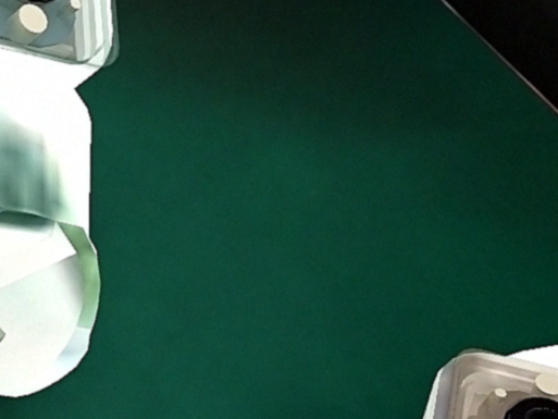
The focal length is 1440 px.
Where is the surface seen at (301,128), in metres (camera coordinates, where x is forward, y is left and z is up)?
(0.565, -0.009, 0.032)

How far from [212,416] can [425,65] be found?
0.649 ft

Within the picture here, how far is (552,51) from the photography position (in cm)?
68.4

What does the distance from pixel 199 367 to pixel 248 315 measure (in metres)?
0.029

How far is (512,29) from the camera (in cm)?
69.3

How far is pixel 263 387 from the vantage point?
1.613 ft

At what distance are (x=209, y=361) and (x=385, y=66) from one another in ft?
0.550

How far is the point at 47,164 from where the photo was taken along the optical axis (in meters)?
0.383

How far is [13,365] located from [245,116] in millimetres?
184

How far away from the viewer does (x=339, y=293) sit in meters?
0.523

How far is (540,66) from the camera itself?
0.694m

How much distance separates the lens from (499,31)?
2.295 ft

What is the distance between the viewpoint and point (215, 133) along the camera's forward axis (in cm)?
55.3

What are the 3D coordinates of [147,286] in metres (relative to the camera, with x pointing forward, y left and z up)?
(0.504, 0.046, -0.027)

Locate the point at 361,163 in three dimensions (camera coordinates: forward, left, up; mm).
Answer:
(563, -32, 18)

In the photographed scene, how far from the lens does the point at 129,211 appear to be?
0.521m
